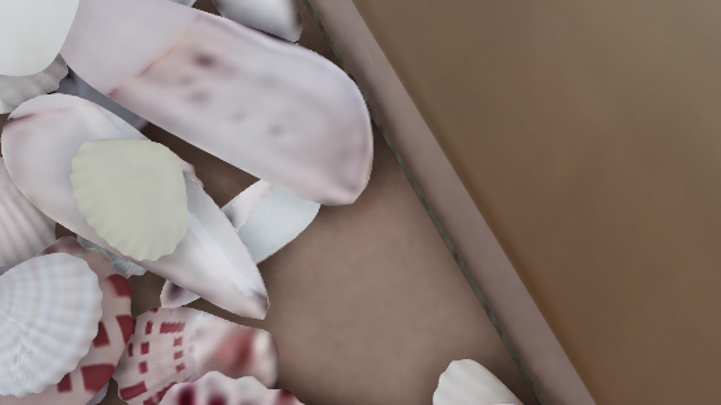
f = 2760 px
What distance is the white cockle at column 58, row 296 from the camera at? Roughly is fine. Reply in plain English. The white cockle at column 58, row 296 has a depth from the camera of 18 in.
From the white cockle at column 58, row 296, how far is the spot at pixel column 511, row 329? Roughly is fine. Reply in plain English. The white cockle at column 58, row 296 and the spot at pixel column 511, row 329 are 3 in apart.
15 in — is the cream cockle at column 114, row 195 closer than that to the camera? Nope.
Is the pale seashell at column 249, row 96 less than 50 in from the camera? Yep.
Give the depth of the spot at pixel column 102, row 404 relative to the camera. Roughly is fine. Reply in plain English. Seen from the camera, the spot at pixel column 102, row 404 lies at a depth of 19 in.
Checking: how far is the spot at pixel column 97, row 388 from my camera right now? Roughly is fine. Reply in plain English. The spot at pixel column 97, row 388 sits 18 in from the camera.
Say whether the spot at pixel column 545, row 143 is located less than 7 in from the camera that shot this. Nope.
